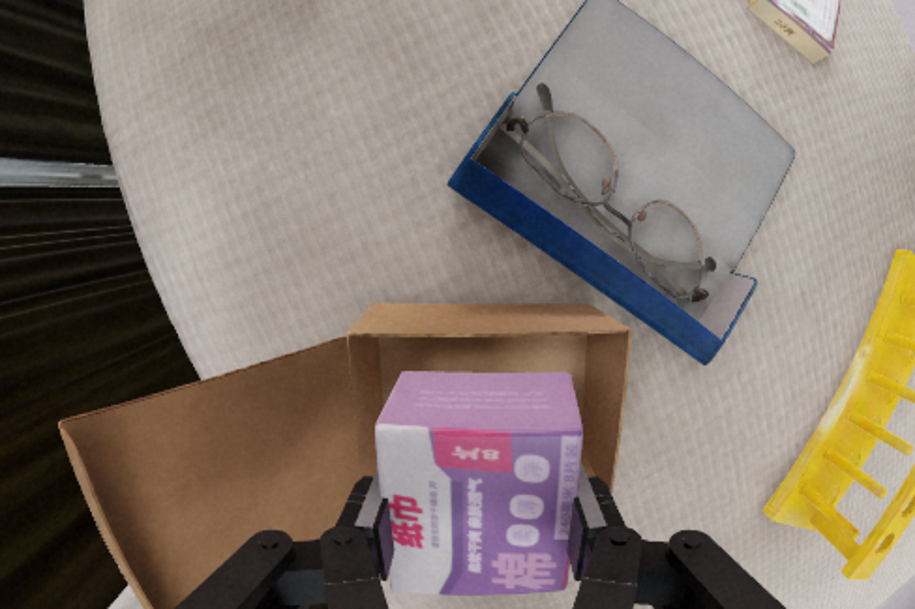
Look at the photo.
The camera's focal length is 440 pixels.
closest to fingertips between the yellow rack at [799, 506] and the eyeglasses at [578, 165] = The eyeglasses.
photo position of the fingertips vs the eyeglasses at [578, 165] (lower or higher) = Lower.
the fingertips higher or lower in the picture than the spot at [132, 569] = Higher.
